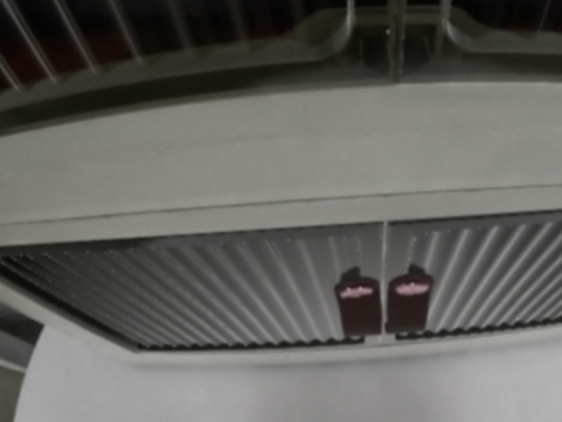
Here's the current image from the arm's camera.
Looking at this photo, what's the depth of the white stacked cabinet at (279, 253)? (Unit: millimetres)

179

Depth estimate for the spot at pixel (330, 95), please. (Unit: millimetres)

93

How far away does the spot at pixel (269, 135) sit from the point where this was shot? (Unit: millimetres)

106

Camera-to-spot at pixel (56, 370) range? (Unit: millimetres)

407

Assess if the spot at pixel (378, 158) is at a larger distance from the camera than the spot at pixel (538, 417). Write 1 for yes and 0 for no.

0

Depth reading at the spot at pixel (442, 146)? (Unit: millimetres)

106

Distance of the spot at pixel (56, 370) relative to the white stacked cabinet at (279, 253)? (Unit: millimetres)

352

